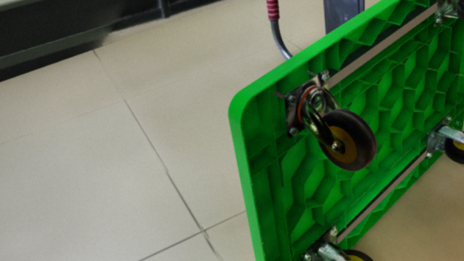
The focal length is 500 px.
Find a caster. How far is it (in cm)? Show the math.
Pixel: (343, 127)
Opposite edges: (295, 87), (357, 170)
Size in the image = sqrt((357 - 295)**2 + (170 - 87)**2) = 104 px
Real size ~ 14.7 cm
Distance from the camera = focal length * real size / size in the image = 500 * 14.7 / 104 = 70.7 cm
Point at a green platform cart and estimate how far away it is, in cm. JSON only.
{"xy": [377, 79], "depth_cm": 87.9}
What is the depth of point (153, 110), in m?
1.49
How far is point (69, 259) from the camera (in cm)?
108.0
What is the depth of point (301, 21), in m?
1.85
